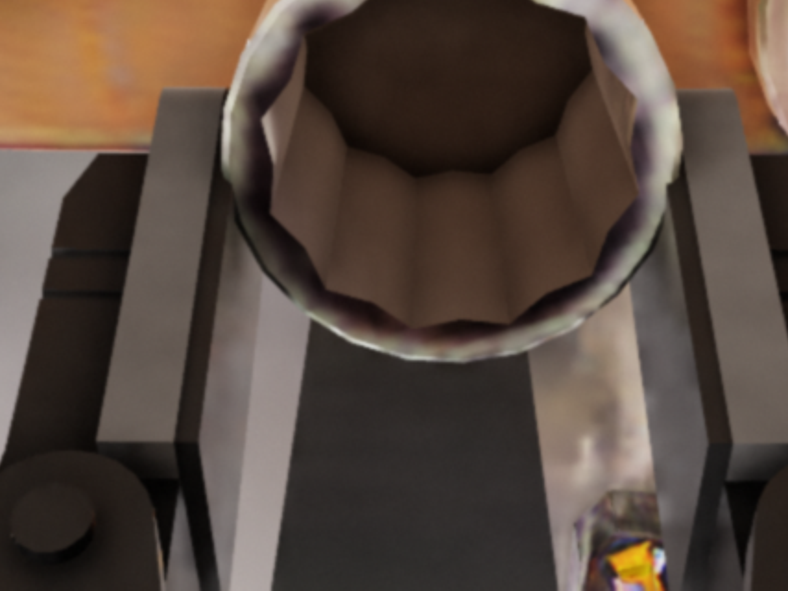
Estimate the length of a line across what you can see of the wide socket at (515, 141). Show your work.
Actual size: about 3.3 cm
Edge pixels: (256, 20), (664, 211)
Apparent size = sqrt((664 - 256)^2 + (211 - 20)^2) = 450 px
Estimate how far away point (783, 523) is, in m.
0.104
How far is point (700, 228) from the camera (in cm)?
12.3
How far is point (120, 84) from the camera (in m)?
0.167
